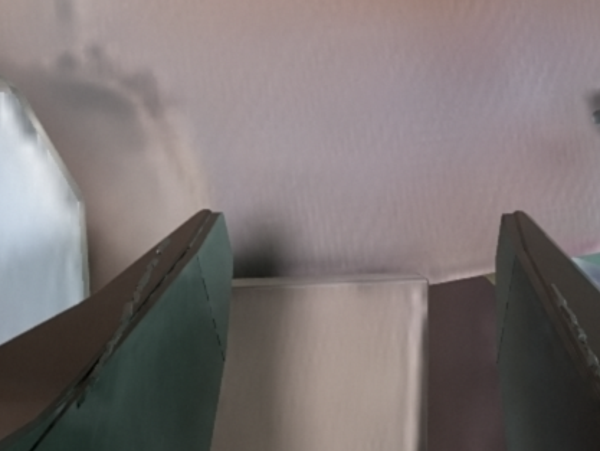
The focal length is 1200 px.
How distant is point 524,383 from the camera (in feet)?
0.406

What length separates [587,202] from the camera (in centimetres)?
27.6

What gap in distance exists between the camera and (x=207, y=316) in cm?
13.8

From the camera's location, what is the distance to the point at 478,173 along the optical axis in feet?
0.872

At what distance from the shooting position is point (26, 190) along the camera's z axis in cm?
20.7

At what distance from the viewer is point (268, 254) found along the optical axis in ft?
0.834

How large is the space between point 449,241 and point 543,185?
2.6 cm

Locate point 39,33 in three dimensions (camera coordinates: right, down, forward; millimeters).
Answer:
(-49, -36, 231)

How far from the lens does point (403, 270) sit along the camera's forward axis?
26.5 centimetres

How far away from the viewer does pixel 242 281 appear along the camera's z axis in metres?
0.250

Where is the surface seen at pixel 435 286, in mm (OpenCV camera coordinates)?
(42, 19, 374)

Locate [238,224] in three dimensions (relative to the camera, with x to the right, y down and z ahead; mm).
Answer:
(-13, 0, 251)

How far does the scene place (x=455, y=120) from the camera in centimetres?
26.1
